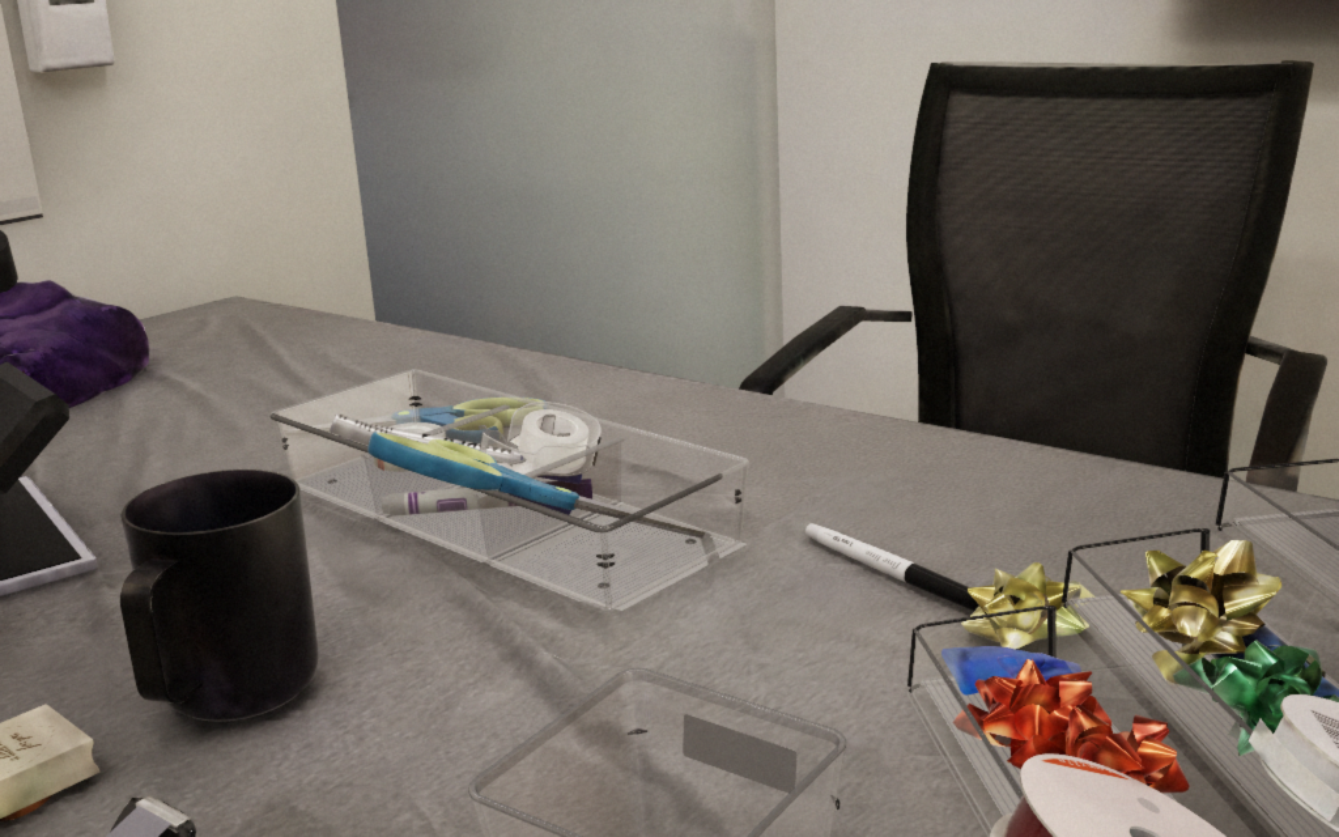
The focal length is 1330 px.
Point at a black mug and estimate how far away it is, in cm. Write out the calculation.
Pixel: (219, 658)
Endpoints: (202, 473), (229, 720)
Size in pixels = sqrt((229 - 202)^2 + (720 - 473)^2) = 248 px
Real size ≈ 12.7 cm
Distance = focal length * real size / size in pixels = 1330 * 12.7 / 248 = 68.1 cm
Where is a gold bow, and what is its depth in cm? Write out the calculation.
Pixel: (1218, 602)
Endpoints: (1161, 636), (1252, 544)
Size in pixels = sqrt((1252 - 1161)^2 + (636 - 544)^2) = 129 px
Real size ≈ 5.7 cm
Distance = focal length * real size / size in pixels = 1330 * 5.7 / 129 = 58.8 cm
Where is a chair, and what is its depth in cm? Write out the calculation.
Pixel: (1151, 264)
Endpoints: (908, 270), (1270, 269)
Size in pixels = sqrt((1270 - 908)^2 + (270 - 269)^2) = 362 px
Real size ≈ 41.8 cm
Distance = focal length * real size / size in pixels = 1330 * 41.8 / 362 = 153.6 cm
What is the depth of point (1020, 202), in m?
1.625
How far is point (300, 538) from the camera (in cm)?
64.7
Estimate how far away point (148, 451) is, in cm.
102.8
